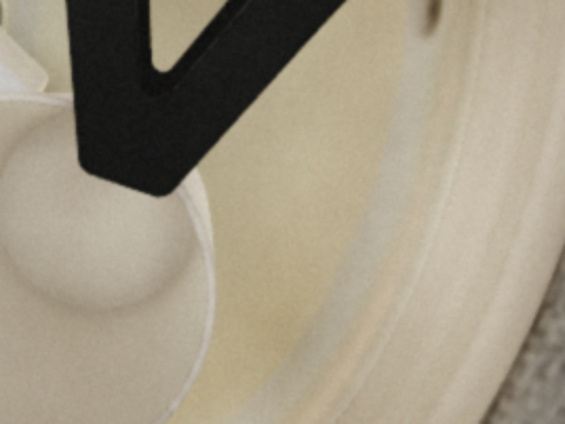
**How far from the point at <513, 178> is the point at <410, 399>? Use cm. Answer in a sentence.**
The point at <410, 399> and the point at <513, 178> sit about 8.2 centimetres from each other.

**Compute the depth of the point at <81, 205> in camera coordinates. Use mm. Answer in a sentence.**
From where the picture was taken, the point at <81, 205> is about 220 millimetres away.

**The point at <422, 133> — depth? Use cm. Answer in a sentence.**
The range from the camera to the point at <422, 133> is 31.4 centimetres.

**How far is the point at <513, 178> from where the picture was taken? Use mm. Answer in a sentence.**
In this image, the depth of the point at <513, 178> is roughly 289 millimetres.

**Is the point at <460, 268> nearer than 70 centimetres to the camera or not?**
Yes

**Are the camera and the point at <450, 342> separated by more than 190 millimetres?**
Yes

